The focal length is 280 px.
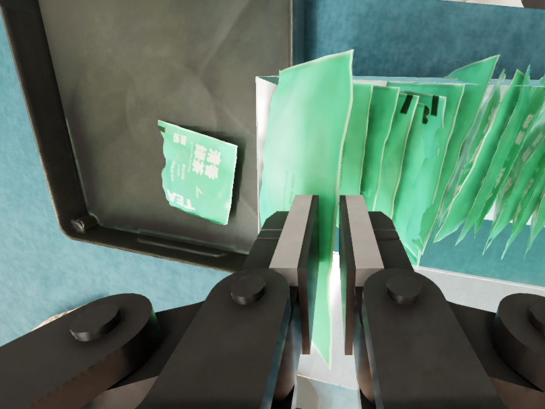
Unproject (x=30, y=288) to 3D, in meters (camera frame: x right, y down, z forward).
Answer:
(-0.343, 0.125, 0.517)

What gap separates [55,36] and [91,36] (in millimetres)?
41

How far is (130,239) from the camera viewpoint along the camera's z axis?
1.148ft

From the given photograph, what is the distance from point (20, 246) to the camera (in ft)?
1.60

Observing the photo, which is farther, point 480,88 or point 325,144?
point 480,88

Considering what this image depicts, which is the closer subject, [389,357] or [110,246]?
[389,357]

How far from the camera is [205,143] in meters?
0.27

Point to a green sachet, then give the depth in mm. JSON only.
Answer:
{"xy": [535, 190], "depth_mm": 111}

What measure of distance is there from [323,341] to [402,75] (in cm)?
18.9

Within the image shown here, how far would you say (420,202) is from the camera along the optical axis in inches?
5.78

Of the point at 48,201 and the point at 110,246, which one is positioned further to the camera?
the point at 48,201

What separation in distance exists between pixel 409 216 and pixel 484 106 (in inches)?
2.82

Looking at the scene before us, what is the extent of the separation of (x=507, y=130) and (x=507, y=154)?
18mm

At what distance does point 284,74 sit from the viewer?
12.1cm

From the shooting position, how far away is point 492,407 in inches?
0.91

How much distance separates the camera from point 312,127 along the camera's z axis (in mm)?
82

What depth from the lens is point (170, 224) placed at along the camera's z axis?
33.5 centimetres

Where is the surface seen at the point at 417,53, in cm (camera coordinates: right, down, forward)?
(10.6, -10.9, 17.9)
